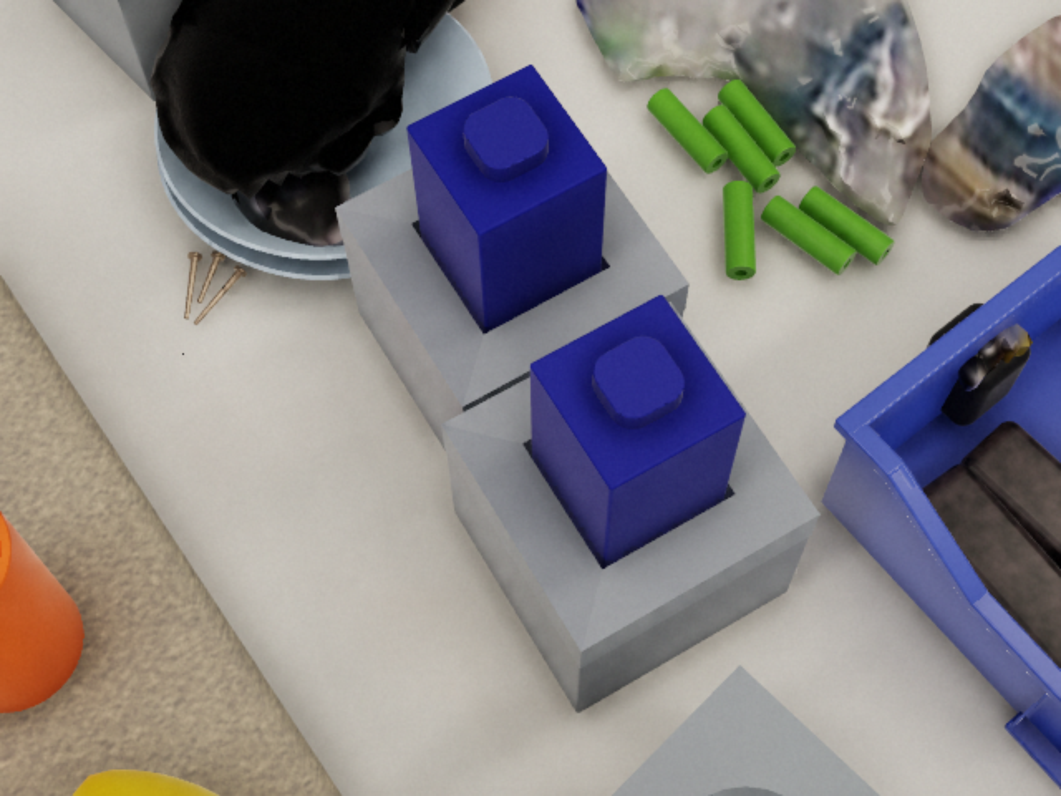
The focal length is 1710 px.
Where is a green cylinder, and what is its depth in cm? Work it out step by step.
Location: (738, 198)
Opposite edges: (737, 180), (741, 279)
Size in pixels = √((741 − 737)² + (279 − 180)²) = 99 px
Actual size ≈ 4.1 cm
Distance = focal length × actual size / size in pixels = 1710 × 4.1 / 99 = 70.8 cm
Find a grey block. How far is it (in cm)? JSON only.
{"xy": [519, 534], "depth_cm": 55.8}
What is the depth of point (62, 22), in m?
0.745
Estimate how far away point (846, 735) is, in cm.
61.1
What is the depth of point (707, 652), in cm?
62.4
